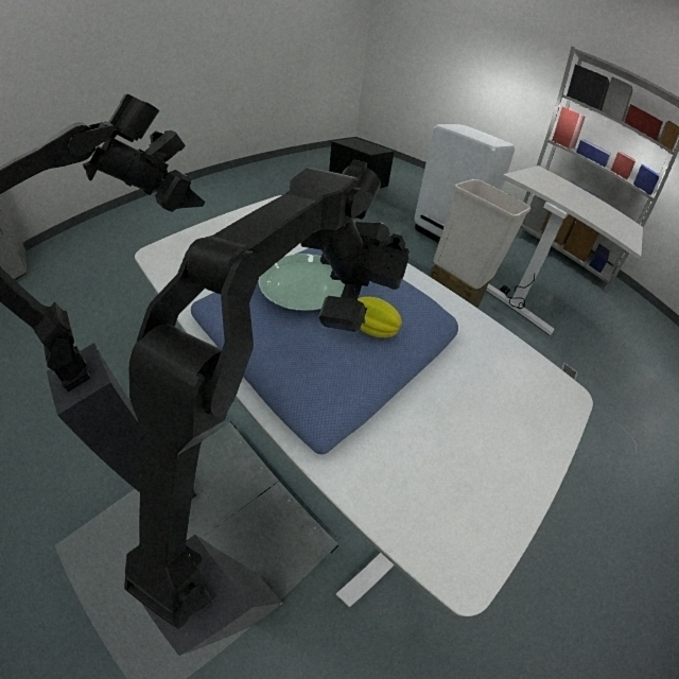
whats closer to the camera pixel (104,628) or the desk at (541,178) pixel (104,628)
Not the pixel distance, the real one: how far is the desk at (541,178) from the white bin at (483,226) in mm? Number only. 637
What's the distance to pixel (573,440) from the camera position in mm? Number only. 593
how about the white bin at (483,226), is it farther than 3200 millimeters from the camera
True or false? false
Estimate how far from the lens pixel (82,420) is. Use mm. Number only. 583
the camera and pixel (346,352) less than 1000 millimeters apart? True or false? true
